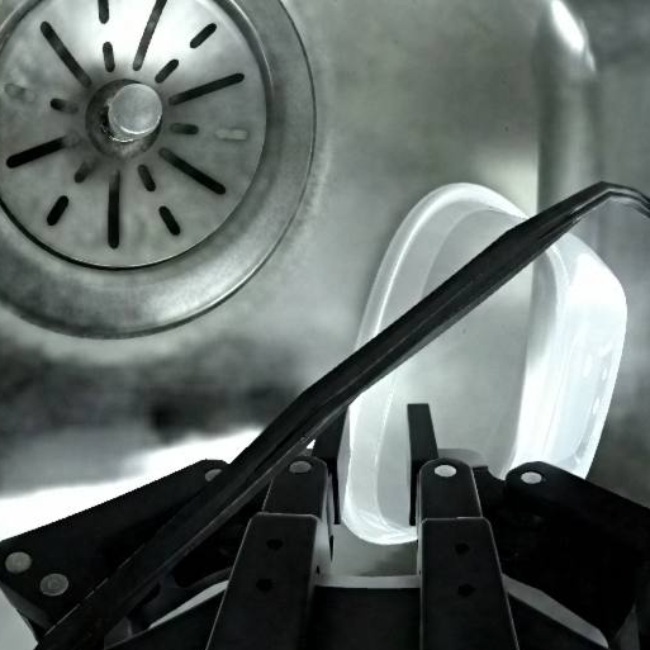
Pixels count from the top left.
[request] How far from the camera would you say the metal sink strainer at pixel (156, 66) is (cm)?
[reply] 10.0
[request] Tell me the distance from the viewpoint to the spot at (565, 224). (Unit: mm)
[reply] 51
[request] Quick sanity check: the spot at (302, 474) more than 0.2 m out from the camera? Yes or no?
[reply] no
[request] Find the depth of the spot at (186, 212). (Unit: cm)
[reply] 11.2
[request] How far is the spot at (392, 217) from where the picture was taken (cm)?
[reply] 14.7
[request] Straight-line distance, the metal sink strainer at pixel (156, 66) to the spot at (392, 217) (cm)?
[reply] 9.7
